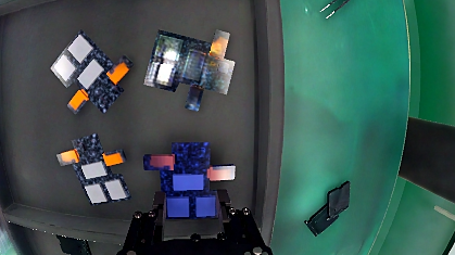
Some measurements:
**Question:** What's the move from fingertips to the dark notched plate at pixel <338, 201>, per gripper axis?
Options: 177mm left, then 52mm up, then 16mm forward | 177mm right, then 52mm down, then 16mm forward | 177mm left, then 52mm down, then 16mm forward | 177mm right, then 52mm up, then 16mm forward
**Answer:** 177mm right, then 52mm down, then 16mm forward

